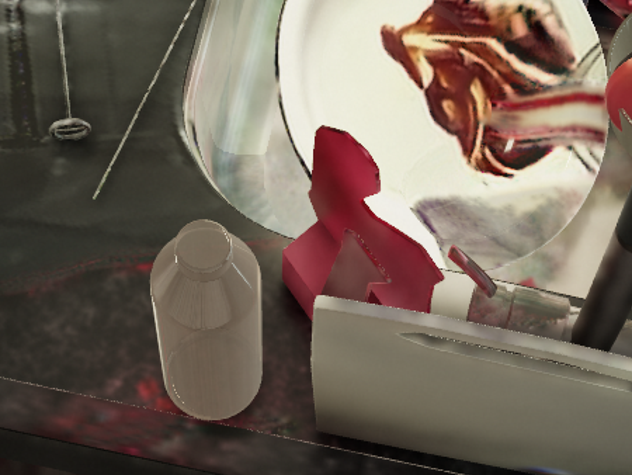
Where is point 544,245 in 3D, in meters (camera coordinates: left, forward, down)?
(-0.136, 1.139, 0.005)

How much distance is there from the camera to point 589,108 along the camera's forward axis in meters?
1.17

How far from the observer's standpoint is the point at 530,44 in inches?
46.43

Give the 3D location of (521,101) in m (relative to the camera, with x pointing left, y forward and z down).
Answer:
(-0.127, 1.183, -0.084)

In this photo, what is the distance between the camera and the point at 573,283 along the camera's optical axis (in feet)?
3.87

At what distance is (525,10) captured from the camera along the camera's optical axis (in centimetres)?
117.4

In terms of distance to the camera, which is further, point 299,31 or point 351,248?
point 299,31

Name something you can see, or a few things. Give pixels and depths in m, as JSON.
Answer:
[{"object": "red container", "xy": [347, 257], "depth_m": 0.889}, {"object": "grey cutting board", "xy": [356, 382], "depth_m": 0.849}, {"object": "translucent bottle", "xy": [207, 323], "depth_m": 0.872}]

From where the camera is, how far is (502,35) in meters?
1.18

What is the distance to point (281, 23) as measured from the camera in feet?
3.54

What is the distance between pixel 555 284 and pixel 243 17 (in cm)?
25.7

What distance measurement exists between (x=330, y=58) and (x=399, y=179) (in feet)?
0.27

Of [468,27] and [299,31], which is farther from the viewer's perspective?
[468,27]

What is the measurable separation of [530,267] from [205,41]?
9.70 inches

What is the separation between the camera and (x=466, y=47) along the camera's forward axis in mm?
1176

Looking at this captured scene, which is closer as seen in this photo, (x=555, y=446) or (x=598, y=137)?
(x=555, y=446)

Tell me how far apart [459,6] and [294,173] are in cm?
14.7

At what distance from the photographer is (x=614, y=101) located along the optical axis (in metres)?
1.16
